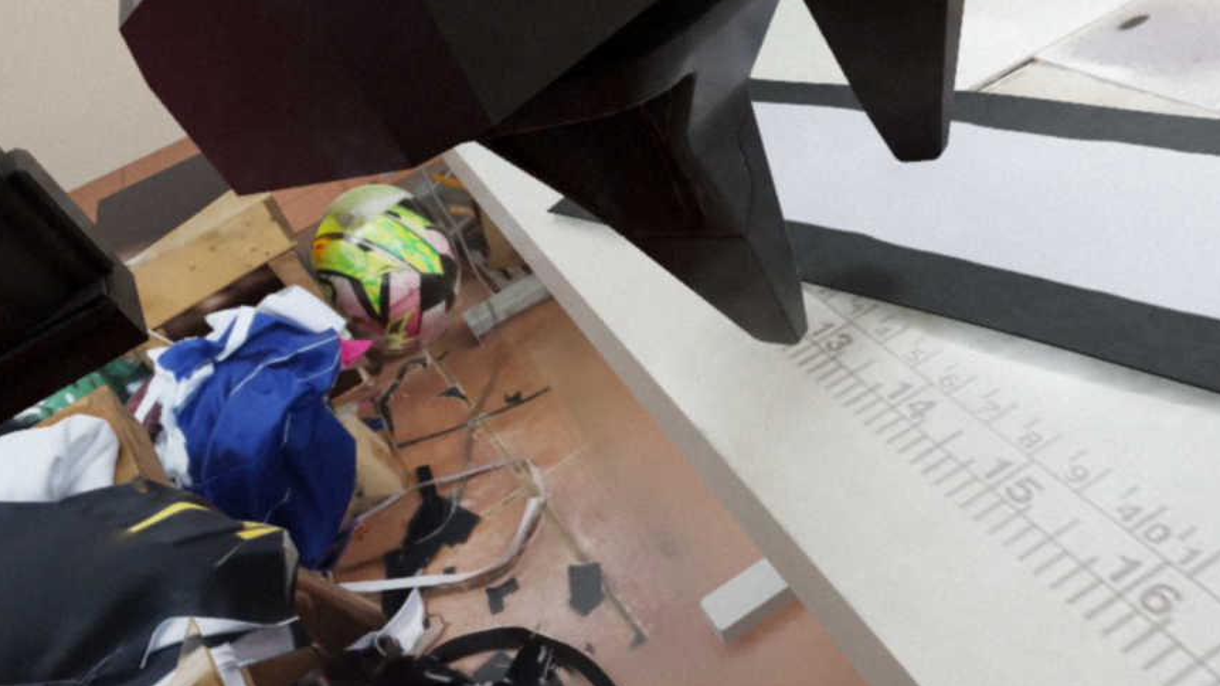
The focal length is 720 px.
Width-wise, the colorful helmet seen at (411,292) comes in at 30 cm.
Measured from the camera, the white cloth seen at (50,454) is 58 cm away.
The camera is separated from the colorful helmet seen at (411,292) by 131 cm.
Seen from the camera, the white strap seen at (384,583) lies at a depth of 104 cm.
